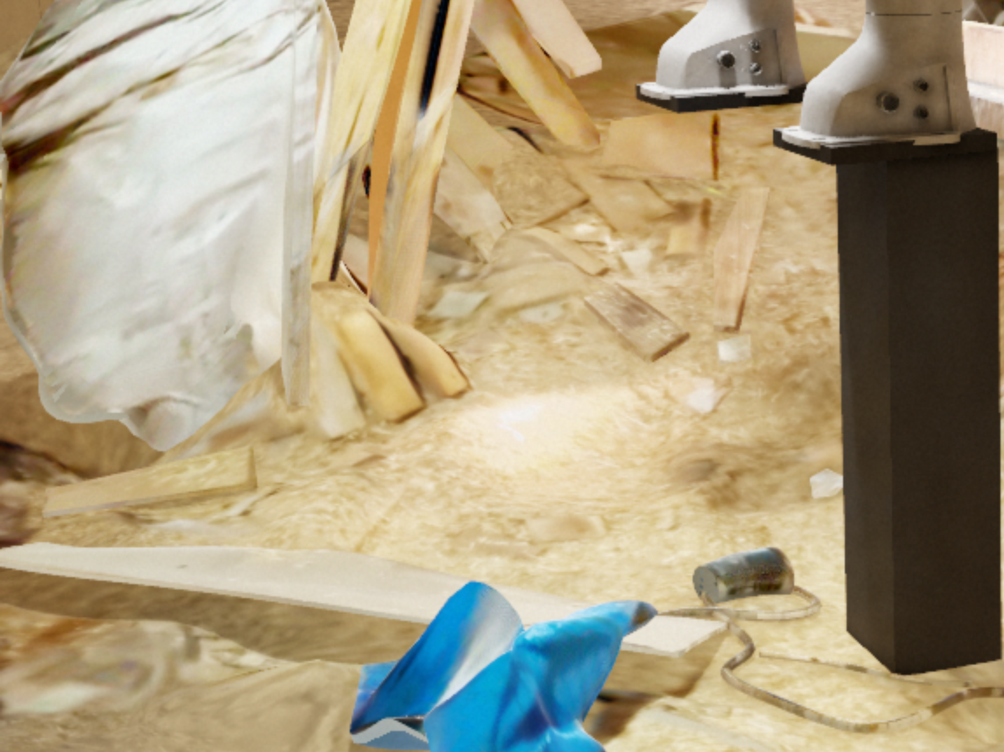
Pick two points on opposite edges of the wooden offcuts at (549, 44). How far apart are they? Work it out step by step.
True size: about 17.0 cm
Endpoints: (504, 75), (578, 25)
Size in the image = sqrt((578 - 504)^2 + (75 - 25)^2) = 89 px
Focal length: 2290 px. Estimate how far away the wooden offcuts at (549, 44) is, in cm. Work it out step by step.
Distance = focal length * true size / size in the image = 2290 * 17.0 / 89 = 437.4 cm
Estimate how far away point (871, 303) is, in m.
2.634
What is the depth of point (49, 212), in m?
3.214
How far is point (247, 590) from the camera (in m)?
2.785
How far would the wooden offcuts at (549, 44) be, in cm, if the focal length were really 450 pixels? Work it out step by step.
Distance = focal length * true size / size in the image = 450 * 17.0 / 89 = 86.0 cm
